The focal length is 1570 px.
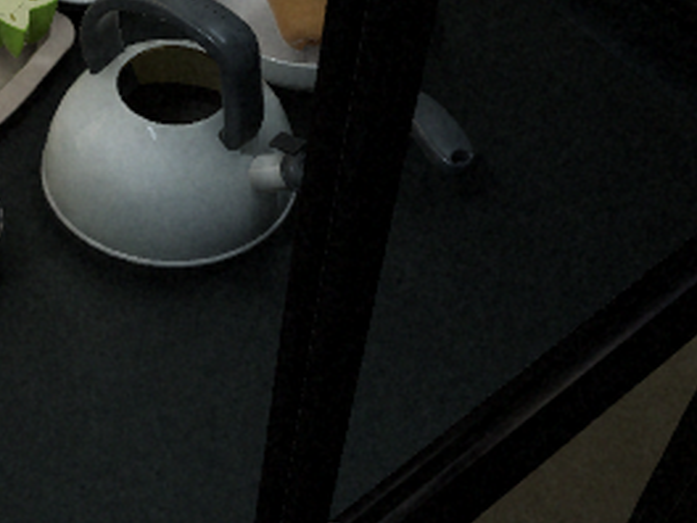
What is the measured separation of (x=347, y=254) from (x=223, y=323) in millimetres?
295

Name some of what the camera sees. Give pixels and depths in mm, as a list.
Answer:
- white kettle (199, 117): 815 mm

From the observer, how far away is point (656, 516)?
52.52 inches

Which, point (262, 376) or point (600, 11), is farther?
point (600, 11)

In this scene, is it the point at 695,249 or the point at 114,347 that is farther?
the point at 695,249

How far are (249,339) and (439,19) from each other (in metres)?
0.25

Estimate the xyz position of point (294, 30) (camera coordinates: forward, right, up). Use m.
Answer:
(0.830, -0.029, 0.121)

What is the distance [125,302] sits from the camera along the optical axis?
73.5cm

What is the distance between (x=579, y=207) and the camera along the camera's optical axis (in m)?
0.81

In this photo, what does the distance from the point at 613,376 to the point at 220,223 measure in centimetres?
19.7

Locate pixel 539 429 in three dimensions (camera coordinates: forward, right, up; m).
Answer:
(0.719, 0.087, -0.076)

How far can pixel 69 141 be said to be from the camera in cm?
73.0

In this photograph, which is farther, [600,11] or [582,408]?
[600,11]

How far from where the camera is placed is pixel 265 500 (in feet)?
1.86

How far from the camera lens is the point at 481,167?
32.27 inches

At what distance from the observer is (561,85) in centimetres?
86.6

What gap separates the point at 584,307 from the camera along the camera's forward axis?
76.7 centimetres

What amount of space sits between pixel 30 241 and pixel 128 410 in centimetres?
11.0
